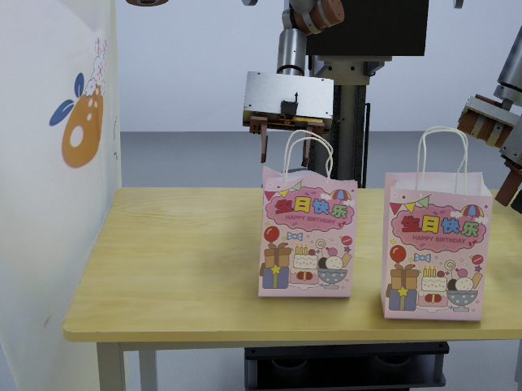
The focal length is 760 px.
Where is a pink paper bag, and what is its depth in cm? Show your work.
Position in the image: (326, 208)
Opposite edges: (262, 212), (357, 216)
Span in pixels = √((357 - 262)² + (216 - 212)²) = 95 px
Real span ≈ 14.8 cm
Distance = focal length · real span / span in pixels = 760 · 14.8 / 95 = 118.4 cm
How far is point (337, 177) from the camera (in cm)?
195.0
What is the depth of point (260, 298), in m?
1.224
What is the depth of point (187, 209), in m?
1.534
